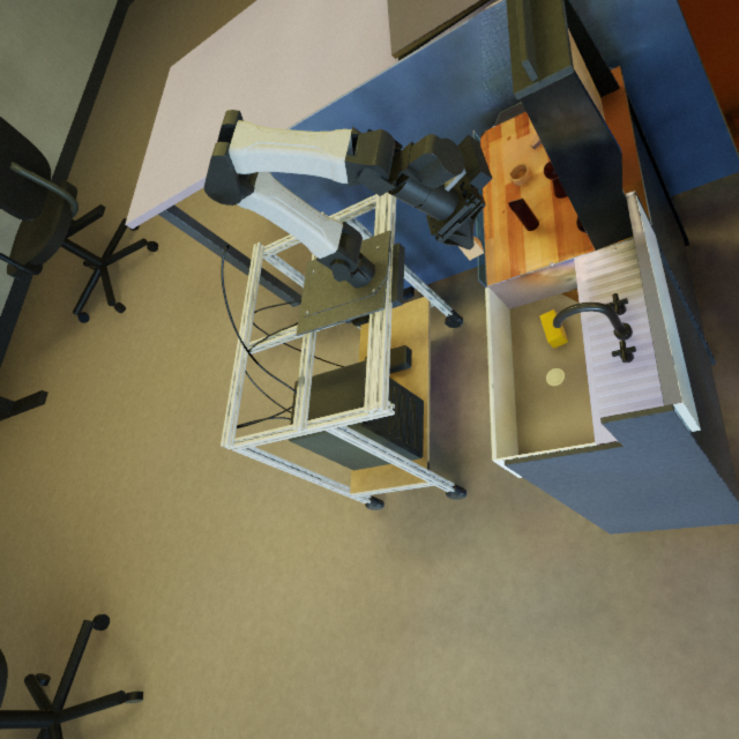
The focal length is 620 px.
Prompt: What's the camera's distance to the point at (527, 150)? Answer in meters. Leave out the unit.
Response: 1.23

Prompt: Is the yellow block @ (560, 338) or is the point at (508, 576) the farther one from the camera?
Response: point at (508, 576)

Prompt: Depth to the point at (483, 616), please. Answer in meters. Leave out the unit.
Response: 1.47

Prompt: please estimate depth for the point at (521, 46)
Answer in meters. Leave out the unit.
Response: 0.76

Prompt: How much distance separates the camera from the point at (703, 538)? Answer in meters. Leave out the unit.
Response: 1.26

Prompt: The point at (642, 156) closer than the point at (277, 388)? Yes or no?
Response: yes

